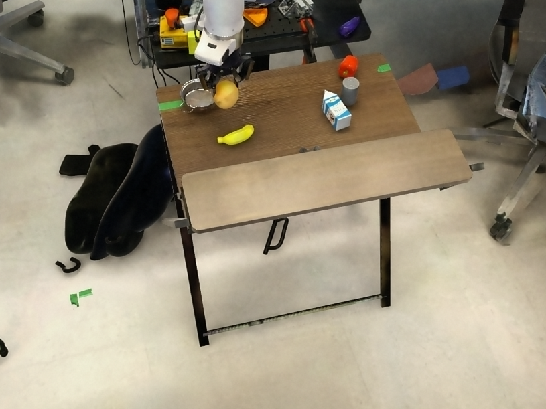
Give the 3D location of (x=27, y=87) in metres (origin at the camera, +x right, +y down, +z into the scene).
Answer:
(-0.958, -0.457, 2.836)

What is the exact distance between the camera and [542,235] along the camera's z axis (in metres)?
2.547

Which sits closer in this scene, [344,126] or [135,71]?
[344,126]

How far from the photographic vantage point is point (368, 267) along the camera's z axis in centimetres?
244.3

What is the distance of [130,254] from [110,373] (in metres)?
0.416

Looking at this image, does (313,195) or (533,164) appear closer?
(313,195)

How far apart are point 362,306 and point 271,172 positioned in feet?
2.978

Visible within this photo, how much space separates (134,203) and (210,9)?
0.878 m

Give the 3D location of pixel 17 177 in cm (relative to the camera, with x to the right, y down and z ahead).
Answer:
(-90.8, -9.8, 258.8)

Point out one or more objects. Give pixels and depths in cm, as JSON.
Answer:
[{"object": "round fruit", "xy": [223, 99], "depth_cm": 175.9}, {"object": "black bag", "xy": [153, 185], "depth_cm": 220.8}, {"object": "chair", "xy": [522, 47], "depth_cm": 230.6}]

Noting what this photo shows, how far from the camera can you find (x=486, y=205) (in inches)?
102.81

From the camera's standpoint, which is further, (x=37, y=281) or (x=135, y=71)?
(x=135, y=71)

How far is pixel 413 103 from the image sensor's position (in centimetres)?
287.7

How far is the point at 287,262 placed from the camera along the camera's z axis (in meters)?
2.440

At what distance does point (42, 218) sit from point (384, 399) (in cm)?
127.8

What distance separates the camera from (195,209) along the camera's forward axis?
5.030 feet

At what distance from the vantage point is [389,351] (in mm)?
2275

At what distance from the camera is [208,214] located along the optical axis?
152.7 cm
